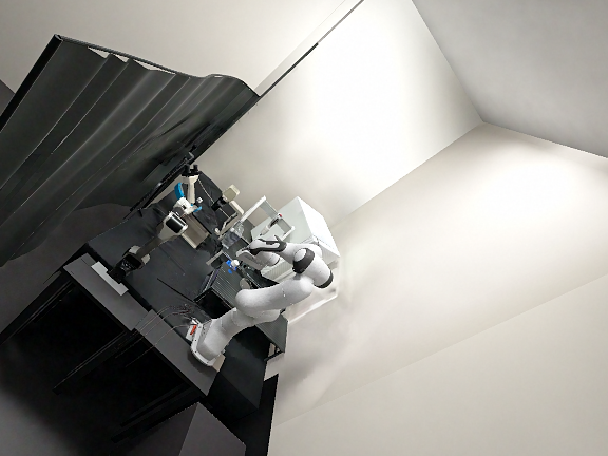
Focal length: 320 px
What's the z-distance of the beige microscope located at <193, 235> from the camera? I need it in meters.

1.93

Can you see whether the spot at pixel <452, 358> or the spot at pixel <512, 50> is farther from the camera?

spot at pixel <512, 50>

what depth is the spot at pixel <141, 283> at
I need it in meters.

1.48

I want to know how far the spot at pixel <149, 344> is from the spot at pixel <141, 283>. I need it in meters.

0.29

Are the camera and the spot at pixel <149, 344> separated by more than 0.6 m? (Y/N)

Y

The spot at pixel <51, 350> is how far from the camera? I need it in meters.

1.65

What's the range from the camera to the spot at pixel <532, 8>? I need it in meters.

1.19

